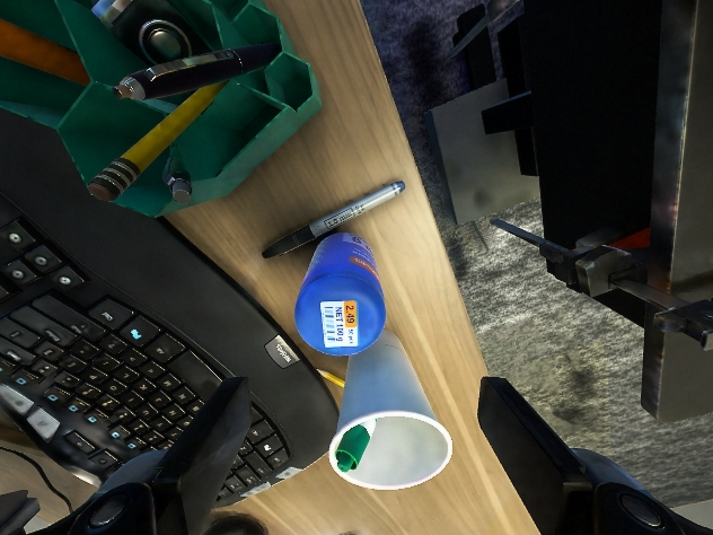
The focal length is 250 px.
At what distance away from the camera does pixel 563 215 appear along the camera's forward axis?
0.390 metres

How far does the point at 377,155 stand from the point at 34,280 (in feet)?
0.935

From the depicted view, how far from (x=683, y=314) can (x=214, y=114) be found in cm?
33.8

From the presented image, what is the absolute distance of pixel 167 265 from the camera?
21.2cm

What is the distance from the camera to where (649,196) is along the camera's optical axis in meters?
0.262

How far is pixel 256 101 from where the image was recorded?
16.7cm

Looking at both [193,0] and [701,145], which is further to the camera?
[701,145]

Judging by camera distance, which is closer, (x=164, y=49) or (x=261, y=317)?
(x=164, y=49)

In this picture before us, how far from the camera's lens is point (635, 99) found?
9.57 inches

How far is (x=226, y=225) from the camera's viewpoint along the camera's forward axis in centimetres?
22.1

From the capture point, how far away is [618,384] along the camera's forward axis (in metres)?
1.360

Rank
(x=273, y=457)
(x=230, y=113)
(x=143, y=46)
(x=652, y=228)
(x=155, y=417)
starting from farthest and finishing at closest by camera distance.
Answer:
(x=273, y=457) → (x=155, y=417) → (x=652, y=228) → (x=230, y=113) → (x=143, y=46)

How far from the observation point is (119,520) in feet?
0.150

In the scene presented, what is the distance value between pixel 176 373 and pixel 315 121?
256 mm

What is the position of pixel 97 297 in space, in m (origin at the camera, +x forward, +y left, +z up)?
(0.208, 0.215, -0.025)

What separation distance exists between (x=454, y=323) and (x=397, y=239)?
11.5 centimetres

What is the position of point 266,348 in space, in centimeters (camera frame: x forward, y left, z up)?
(25.1, 8.9, -8.0)
